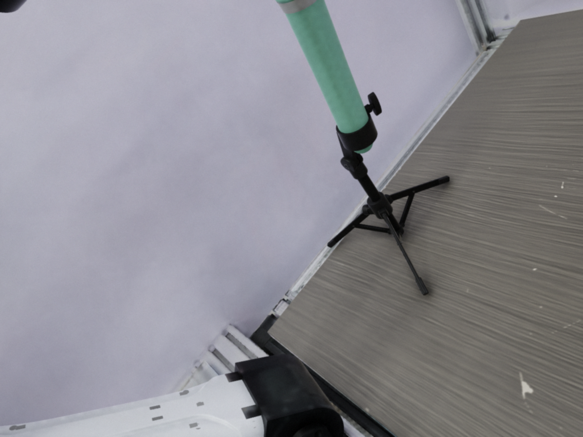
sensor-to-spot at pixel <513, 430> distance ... 37 cm
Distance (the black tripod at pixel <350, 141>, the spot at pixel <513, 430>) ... 29 cm
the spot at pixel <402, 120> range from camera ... 82 cm
